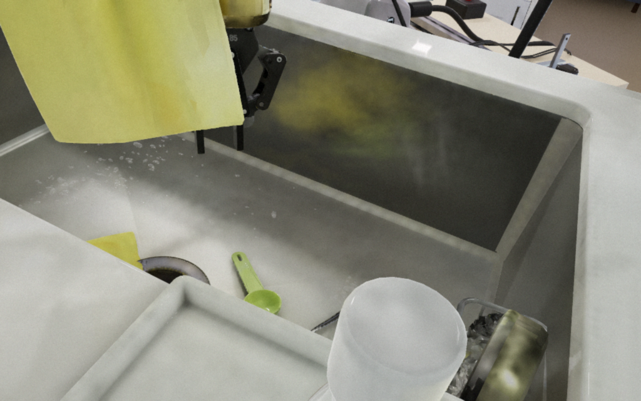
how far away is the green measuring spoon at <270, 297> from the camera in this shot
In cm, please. 53.6 cm
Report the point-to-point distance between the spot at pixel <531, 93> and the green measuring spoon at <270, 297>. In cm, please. 36.5 cm
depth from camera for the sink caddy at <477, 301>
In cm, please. 34.5 cm
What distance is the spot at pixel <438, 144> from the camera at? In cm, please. 58.5 cm
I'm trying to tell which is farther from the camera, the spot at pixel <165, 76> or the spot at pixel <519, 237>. the spot at pixel <519, 237>
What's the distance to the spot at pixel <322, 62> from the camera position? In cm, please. 59.6 cm
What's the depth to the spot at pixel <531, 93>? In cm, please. 50.6 cm
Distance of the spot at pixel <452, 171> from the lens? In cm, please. 59.5 cm
